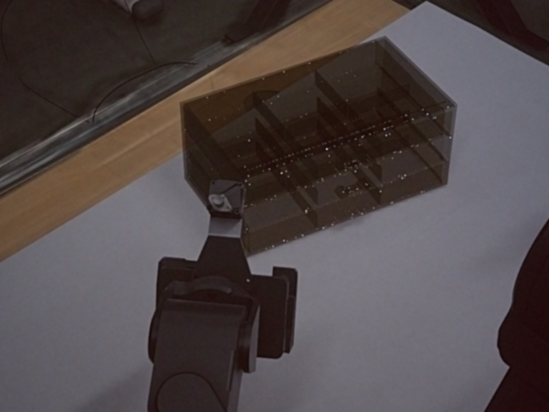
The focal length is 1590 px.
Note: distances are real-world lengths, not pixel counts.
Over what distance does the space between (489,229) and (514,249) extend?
0.121 feet

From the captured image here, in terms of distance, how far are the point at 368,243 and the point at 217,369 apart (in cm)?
46.2

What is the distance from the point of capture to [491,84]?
5.723 ft

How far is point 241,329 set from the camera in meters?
1.142

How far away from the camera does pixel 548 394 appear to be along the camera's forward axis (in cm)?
90.0

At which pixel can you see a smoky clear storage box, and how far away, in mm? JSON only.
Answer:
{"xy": [316, 164], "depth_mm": 1502}

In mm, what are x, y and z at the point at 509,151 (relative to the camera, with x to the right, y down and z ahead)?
(245, -56, 1656)

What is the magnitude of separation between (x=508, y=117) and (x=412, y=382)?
1.319ft

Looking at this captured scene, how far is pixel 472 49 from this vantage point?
1794 mm

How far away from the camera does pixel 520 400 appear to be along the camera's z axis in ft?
2.987

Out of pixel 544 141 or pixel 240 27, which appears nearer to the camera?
pixel 544 141

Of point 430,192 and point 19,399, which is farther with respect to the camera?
point 430,192

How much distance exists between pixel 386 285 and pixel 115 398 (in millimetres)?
284

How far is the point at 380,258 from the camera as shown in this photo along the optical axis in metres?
1.536

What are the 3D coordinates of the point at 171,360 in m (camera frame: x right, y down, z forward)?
(-0.073, 0.109, 1.123)

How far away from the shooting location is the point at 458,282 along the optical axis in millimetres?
1511

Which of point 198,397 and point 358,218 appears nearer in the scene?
point 198,397

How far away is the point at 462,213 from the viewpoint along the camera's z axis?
1585mm
